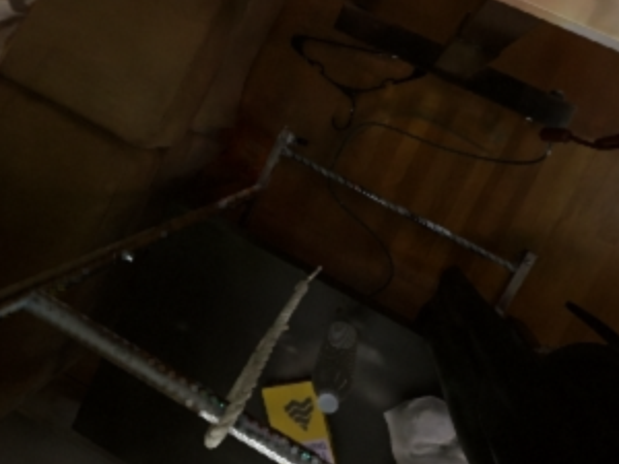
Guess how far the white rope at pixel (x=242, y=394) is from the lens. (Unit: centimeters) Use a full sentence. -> In this image, the depth of the white rope at pixel (x=242, y=394) is roughly 38.2cm.
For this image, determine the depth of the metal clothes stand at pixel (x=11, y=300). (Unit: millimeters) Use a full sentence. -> Relative to the camera, the metal clothes stand at pixel (x=11, y=300) sits at a depth of 378mm.
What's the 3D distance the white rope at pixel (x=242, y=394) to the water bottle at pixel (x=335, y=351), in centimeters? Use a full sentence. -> The real-world distance between the white rope at pixel (x=242, y=394) and the water bottle at pixel (x=335, y=351) is approximately 32.3cm.
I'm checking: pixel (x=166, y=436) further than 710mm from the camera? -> yes
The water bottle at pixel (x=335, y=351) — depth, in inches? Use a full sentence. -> From where the picture was taken, the water bottle at pixel (x=335, y=351) is about 27.0in away.
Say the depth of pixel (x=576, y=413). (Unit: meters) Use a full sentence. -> Pixel (x=576, y=413) is at a depth of 0.506m.
